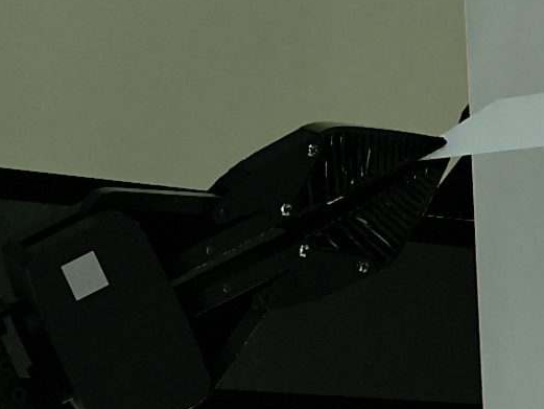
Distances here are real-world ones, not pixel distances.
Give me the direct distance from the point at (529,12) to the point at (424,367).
approx. 465 mm
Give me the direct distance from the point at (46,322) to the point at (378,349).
approx. 689 mm
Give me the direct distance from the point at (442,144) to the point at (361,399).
approx. 619 mm
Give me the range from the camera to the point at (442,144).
approx. 949 mm
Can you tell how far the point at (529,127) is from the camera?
approx. 923 mm
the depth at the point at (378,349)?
approx. 1562 mm
